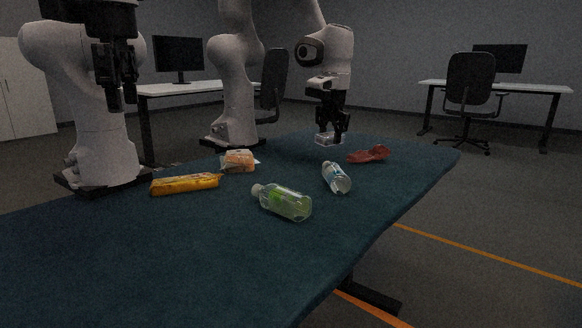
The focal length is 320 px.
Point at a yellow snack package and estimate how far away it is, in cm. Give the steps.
Pixel: (203, 179)
Edge pixels: (149, 189), (218, 180)
Span in pixels = √((218 − 149)² + (189 − 180)²) = 70 px
Real span ≈ 17.0 cm
Depth = focal length × real span / span in pixels = 320 × 17.0 / 70 = 77.7 cm
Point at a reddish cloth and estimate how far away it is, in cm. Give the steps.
Pixel: (374, 152)
Edge pixels: (346, 157), (390, 150)
Span in pixels = √((390 − 346)² + (157 − 150)²) = 45 px
Real span ≈ 14.8 cm
Depth = focal length × real span / span in pixels = 320 × 14.8 / 45 = 105.2 cm
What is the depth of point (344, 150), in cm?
121.4
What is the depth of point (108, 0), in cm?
46.6
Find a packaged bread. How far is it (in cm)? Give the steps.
Pixel: (245, 160)
Edge pixels: (220, 161), (256, 160)
Span in pixels = √((256 − 220)² + (161 − 160)²) = 36 px
Real span ≈ 11.5 cm
Depth = focal length × real span / span in pixels = 320 × 11.5 / 36 = 102.2 cm
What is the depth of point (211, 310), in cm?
45.3
